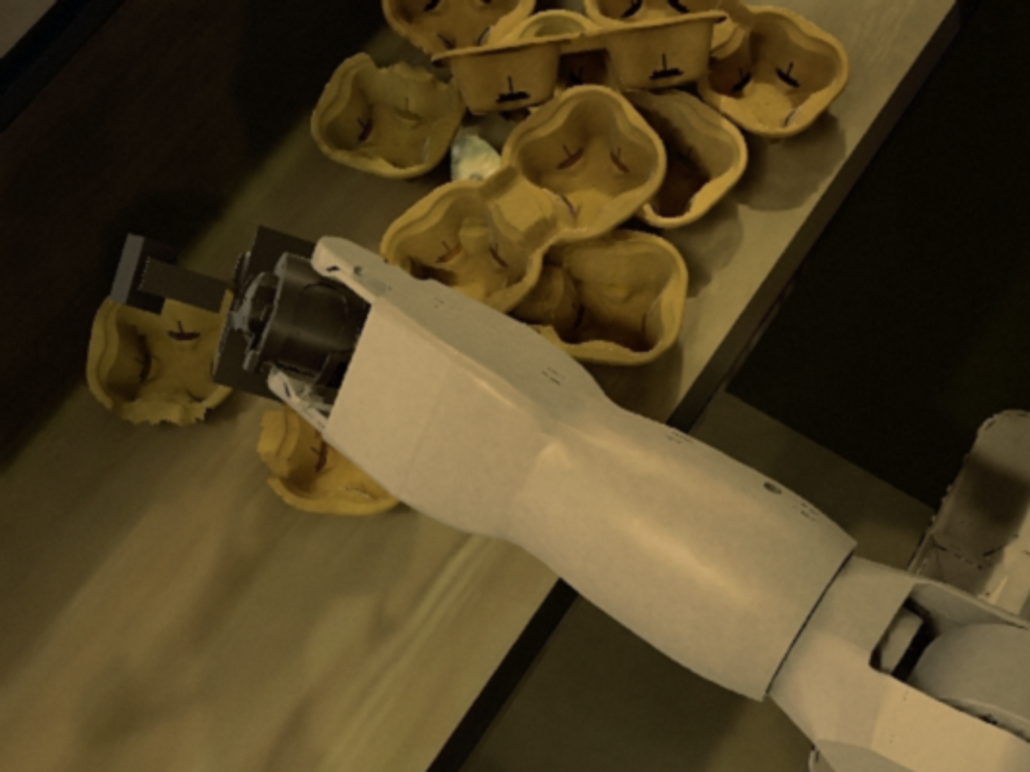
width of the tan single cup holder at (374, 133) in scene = 109 millimetres
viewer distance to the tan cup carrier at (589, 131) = 1126 millimetres
